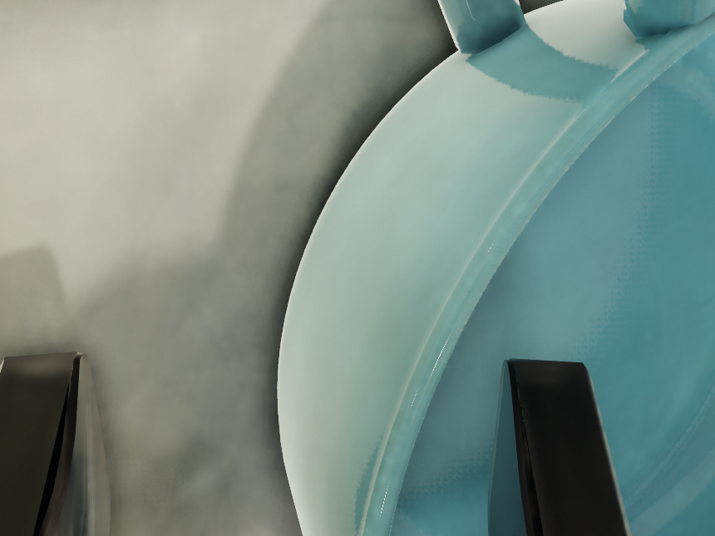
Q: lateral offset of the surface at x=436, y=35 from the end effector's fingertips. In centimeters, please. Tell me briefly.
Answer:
Roughly 1.5 cm to the right.
